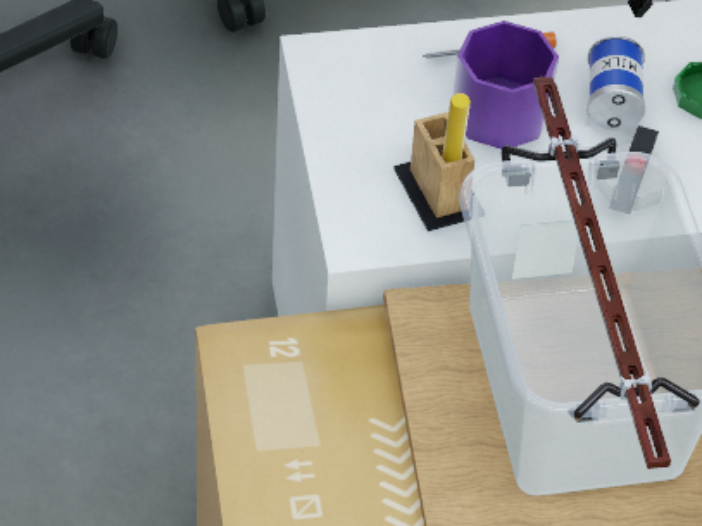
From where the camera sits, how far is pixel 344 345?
2033 mm

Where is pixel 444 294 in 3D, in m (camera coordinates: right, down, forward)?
(0.082, 0.027, 2.057)

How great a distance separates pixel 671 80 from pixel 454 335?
36.9 centimetres

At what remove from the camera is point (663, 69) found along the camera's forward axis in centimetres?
222.0

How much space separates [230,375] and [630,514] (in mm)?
363

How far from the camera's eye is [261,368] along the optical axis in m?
2.013

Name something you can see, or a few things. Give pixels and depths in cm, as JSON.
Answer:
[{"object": "office chair", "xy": [45, 33], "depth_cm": 261.1}, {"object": "clear plastic basket", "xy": [583, 363], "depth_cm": 201.4}]

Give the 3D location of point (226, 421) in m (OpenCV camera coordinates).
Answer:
(-0.105, 0.134, 1.972)

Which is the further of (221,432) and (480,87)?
(480,87)

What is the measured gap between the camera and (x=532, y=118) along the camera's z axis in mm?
2125

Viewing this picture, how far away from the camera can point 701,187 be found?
212.5cm

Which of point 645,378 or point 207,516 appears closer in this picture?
point 645,378

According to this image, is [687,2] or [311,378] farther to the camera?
[687,2]

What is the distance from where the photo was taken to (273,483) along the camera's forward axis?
1.931 m

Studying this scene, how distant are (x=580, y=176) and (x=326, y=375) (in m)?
0.283

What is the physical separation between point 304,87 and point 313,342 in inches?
10.93

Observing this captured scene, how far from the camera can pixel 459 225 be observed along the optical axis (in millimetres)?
2082

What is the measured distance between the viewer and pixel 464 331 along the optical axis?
6.663 ft
